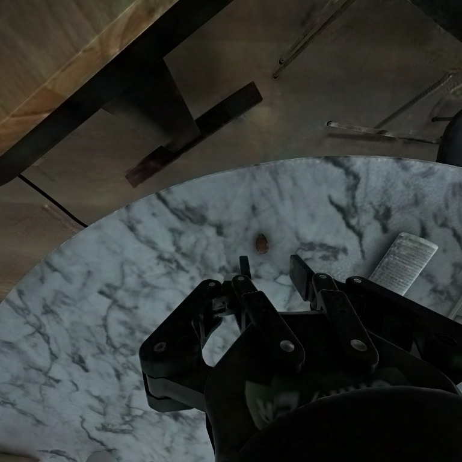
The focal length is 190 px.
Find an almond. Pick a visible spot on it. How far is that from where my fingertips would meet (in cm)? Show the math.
Where the fingertips would meet: at (268, 265), depth: about 17.0 cm
Almond: at (260, 240), depth: about 18.7 cm
Ahead = object depth - fingertip depth = 18.7 - 17.0 = 1.7 cm
Right of the fingertips: about -0.4 cm
Down from the fingertips: about -2.1 cm
Total distance = sqrt(ahead^2 + right^2 + down^2) = sqrt(1.7^2 + (-0.4)^2 + (-2.1)^2) = 2.7 cm
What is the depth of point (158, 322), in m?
0.221
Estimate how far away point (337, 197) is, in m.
0.184
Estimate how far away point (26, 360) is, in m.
0.236
